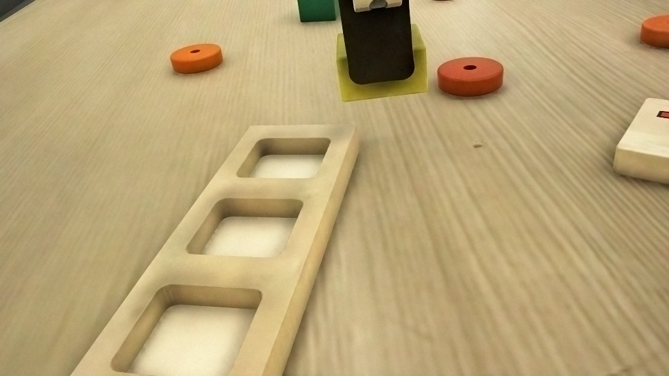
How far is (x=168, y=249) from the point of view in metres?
0.20

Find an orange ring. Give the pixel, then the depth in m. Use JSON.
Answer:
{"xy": [210, 52], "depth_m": 0.403}

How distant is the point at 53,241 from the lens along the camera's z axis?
0.780ft

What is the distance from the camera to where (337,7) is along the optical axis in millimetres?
476

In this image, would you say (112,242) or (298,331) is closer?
(298,331)

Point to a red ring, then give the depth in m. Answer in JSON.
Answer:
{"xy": [472, 83], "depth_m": 0.307}

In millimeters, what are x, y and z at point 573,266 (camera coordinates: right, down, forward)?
(80, 26, 189)

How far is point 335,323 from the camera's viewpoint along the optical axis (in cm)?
17.9

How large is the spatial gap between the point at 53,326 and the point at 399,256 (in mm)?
122

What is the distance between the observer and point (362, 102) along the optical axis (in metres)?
0.32

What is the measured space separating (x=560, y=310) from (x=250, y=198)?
11.8 cm

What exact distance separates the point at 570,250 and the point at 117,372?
0.15 metres

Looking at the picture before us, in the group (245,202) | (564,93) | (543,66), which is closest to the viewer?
(245,202)

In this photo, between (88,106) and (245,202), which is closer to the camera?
(245,202)

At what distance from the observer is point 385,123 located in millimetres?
297

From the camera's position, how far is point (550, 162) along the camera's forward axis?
24.6 centimetres

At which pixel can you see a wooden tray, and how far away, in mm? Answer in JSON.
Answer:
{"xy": [251, 311], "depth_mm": 181}

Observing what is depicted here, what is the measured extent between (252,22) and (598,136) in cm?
33.1

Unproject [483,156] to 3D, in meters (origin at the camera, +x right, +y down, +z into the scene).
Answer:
(0.068, -0.014, 0.257)

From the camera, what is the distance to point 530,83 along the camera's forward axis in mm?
320
